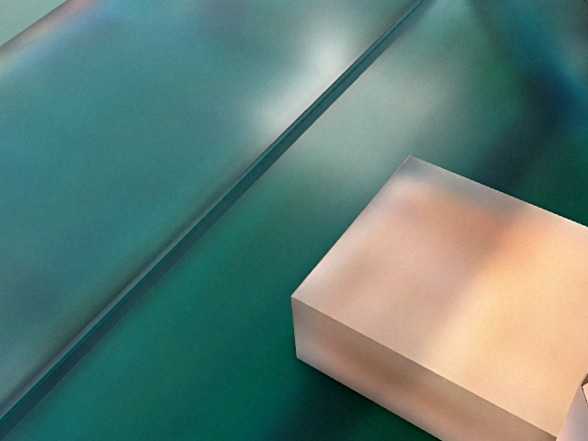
- pixel (80, 436) depth value: 63.5 centimetres.
- pixel (587, 85) distance from lens: 89.8 centimetres.
- which farther pixel (374, 203) vs pixel (317, 174): Pixel (317, 174).
- range to pixel (451, 158): 83.1 centimetres.
- estimated depth of pixel (197, 254): 76.0 centimetres.
- depth reading for pixel (320, 397): 64.8 centimetres.
- spatial distance pixel (317, 174) to pixel (451, 158): 14.4 centimetres.
